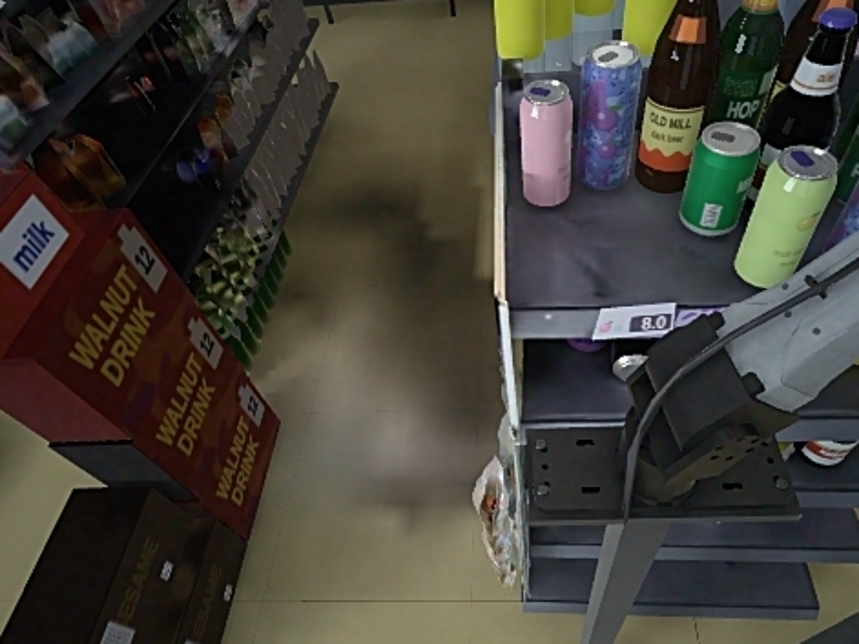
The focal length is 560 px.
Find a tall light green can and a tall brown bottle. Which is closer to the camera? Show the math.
Tall light green can: at (785, 183), depth: about 49.9 cm
Tall brown bottle: at (673, 106), depth: about 61.0 cm
Compare the depths: 49.9 < 61.0
Closer to the camera: tall light green can
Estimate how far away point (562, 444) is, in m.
0.474
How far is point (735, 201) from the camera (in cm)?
60.7
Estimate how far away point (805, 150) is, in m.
0.517
